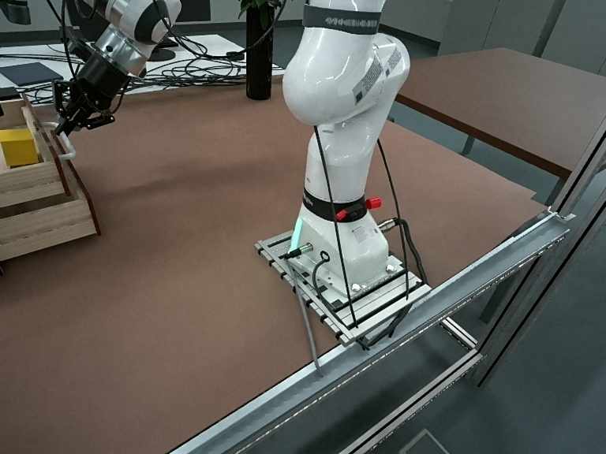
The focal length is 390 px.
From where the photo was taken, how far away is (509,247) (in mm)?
926

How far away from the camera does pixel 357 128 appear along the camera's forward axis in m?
0.637

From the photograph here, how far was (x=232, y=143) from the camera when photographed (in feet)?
3.793

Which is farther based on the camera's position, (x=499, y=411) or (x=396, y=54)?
(x=499, y=411)

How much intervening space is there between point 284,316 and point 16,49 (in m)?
1.804

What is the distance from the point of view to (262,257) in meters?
0.774

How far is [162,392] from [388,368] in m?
1.107

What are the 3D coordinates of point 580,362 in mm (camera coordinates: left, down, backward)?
(-1122, 547, -1577)

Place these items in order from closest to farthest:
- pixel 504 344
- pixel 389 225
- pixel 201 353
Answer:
pixel 201 353
pixel 389 225
pixel 504 344

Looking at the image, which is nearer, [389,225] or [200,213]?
[389,225]

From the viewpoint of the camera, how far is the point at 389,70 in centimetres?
57.5

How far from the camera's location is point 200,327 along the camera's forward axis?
2.082ft

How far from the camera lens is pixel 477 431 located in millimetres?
1314

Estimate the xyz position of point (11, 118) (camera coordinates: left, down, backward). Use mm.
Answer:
(622, -232, -832)

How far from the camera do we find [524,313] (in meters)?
1.203

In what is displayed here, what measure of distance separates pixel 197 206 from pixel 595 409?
1576mm

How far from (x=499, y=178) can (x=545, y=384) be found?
88.9 cm
